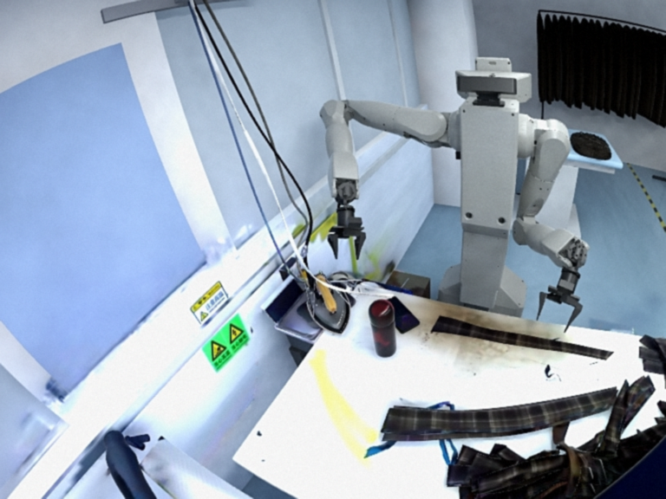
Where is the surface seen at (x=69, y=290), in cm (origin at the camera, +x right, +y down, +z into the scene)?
(-63.5, 9.9, 59.1)

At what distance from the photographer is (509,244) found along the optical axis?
2364 millimetres

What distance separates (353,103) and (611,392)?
4.432ft

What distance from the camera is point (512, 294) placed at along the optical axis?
145.0 centimetres

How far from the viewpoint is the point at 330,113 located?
1189 mm

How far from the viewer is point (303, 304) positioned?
1.201 m

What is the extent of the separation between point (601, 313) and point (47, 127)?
2.760m

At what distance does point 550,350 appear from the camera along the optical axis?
80.1 centimetres

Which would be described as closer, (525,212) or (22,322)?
(22,322)

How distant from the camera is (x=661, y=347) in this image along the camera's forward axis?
606 millimetres

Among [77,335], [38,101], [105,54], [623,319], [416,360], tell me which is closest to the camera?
[38,101]

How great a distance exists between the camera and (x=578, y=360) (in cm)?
73.7

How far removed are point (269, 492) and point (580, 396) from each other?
139.6 cm

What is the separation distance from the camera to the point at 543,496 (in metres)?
0.431

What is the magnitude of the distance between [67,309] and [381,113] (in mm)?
1181

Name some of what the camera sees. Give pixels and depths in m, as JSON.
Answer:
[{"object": "dark red bottle", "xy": [381, 324], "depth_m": 0.842}, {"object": "brown strap", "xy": [560, 432], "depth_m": 0.586}, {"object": "dark tartan strap", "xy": [585, 351], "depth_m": 0.749}, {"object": "steam iron", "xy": [338, 310], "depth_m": 1.086}, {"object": "white cord", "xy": [263, 170], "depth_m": 0.843}]

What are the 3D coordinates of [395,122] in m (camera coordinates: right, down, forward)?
(0.229, -0.462, 1.094)

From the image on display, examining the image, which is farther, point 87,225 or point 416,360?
point 416,360
